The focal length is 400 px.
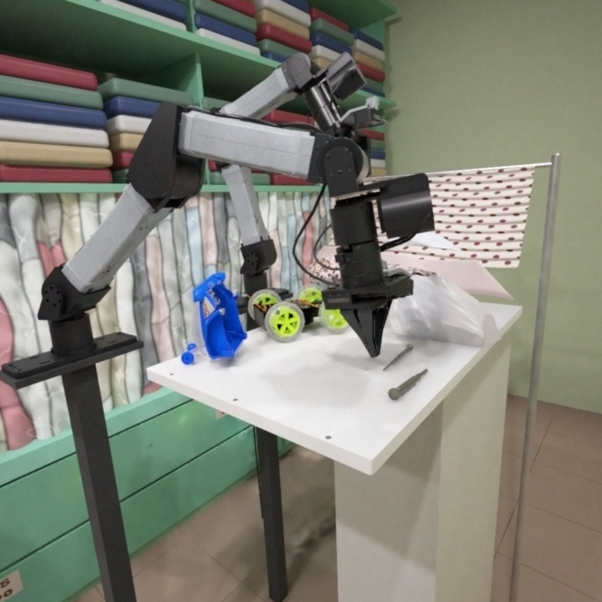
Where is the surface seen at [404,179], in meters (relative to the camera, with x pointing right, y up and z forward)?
(0.123, 0.145, 0.474)

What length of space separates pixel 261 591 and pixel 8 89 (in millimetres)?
1643

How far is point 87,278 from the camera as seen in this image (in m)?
0.617

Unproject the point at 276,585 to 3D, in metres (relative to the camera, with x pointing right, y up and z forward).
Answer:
(-0.076, -0.881, 1.237)

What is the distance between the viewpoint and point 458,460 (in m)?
0.672

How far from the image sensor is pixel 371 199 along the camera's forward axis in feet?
1.601

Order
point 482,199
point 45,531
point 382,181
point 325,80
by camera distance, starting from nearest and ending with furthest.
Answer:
point 382,181 → point 325,80 → point 482,199 → point 45,531

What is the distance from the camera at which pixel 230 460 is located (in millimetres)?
1729

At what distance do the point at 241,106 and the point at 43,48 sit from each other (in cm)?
98.4

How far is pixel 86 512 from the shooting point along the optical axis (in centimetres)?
128.2

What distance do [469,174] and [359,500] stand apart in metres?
0.785

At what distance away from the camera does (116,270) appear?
2.109ft

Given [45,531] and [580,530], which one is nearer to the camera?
[45,531]

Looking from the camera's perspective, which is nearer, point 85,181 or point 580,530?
point 85,181

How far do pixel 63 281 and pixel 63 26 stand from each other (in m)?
1.074

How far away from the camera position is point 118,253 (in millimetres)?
602

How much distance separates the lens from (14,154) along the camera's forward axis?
1064mm
